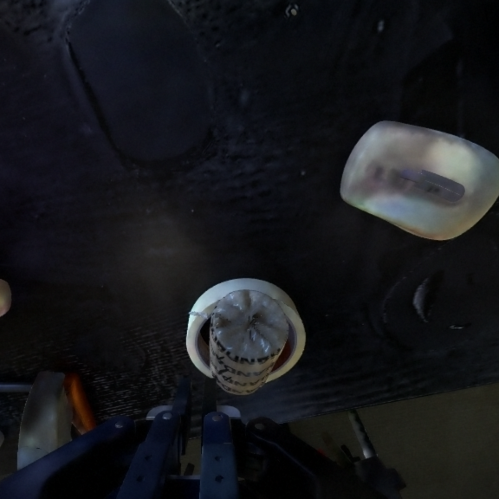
* **the white computer mouse distance from viewpoint:** 171 millimetres
* **the wrapped roll seen at (259, 343) aperture needed:** 49 millimetres
* **the wrapped roll seen at (259, 343) depth from viewpoint:** 177 millimetres
* **the white computer mouse overall length:** 93 millimetres
